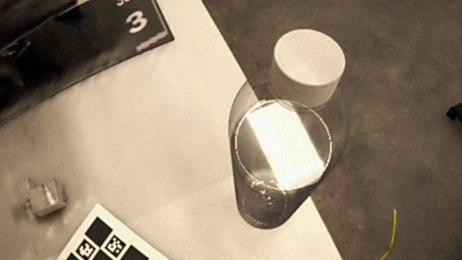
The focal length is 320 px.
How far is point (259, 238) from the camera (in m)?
0.388
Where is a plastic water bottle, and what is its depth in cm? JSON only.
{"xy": [316, 140], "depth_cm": 15.0}
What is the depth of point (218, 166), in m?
0.416
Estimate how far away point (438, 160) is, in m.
1.344
